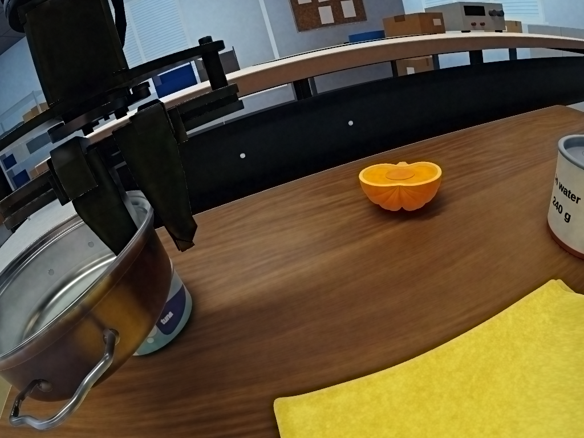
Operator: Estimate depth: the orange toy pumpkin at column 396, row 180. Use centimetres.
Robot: 19
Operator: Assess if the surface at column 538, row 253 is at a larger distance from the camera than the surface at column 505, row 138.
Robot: no
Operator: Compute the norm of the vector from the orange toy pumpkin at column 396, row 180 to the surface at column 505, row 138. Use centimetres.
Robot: 20
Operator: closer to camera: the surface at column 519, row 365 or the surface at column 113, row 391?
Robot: surface at column 519, row 365
